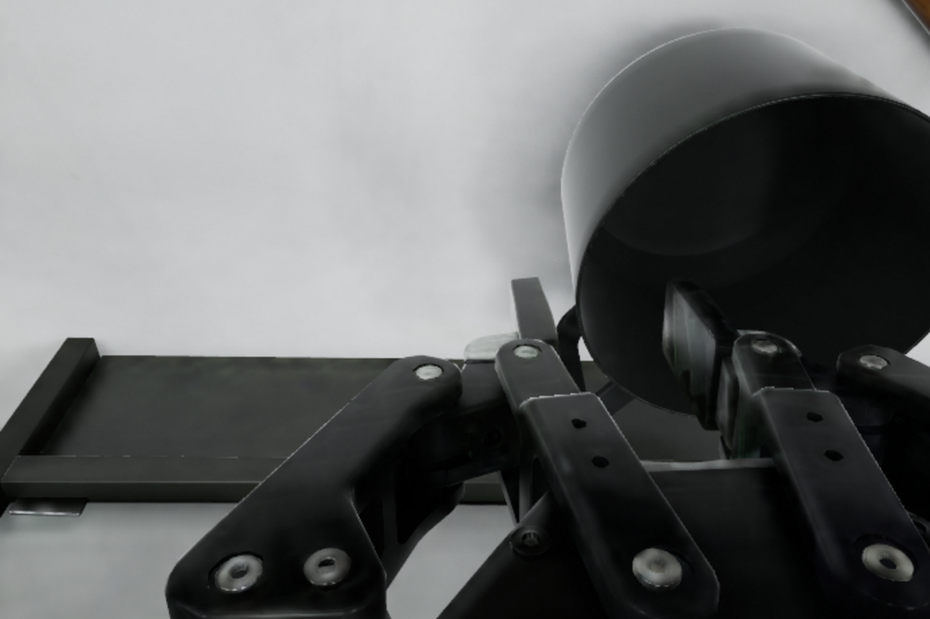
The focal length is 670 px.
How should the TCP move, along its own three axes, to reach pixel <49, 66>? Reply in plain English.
Move the gripper 18.6 cm to the left, 5.4 cm up and 10.3 cm forward.
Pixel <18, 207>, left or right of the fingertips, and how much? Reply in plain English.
Roughly 21.9 cm to the left.
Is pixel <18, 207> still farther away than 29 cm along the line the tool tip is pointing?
no
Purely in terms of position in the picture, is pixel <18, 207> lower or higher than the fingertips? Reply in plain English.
In the picture, pixel <18, 207> appears higher than the fingertips.
